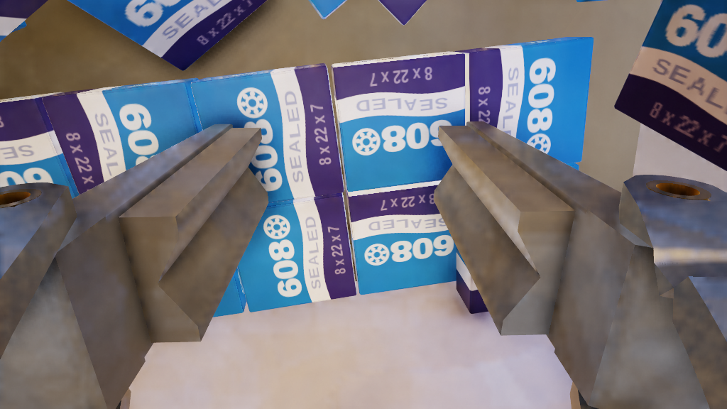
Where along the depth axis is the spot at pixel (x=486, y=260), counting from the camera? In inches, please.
I'd estimate 2.9 in.
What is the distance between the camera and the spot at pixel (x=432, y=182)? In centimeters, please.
That's 12.4 cm.
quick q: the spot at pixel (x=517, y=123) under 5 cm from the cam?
no
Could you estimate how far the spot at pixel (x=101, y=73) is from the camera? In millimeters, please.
113 mm, roughly.
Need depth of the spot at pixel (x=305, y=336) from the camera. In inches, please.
The camera is 4.8 in from the spot at pixel (x=305, y=336).
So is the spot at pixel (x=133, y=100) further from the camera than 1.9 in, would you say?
yes
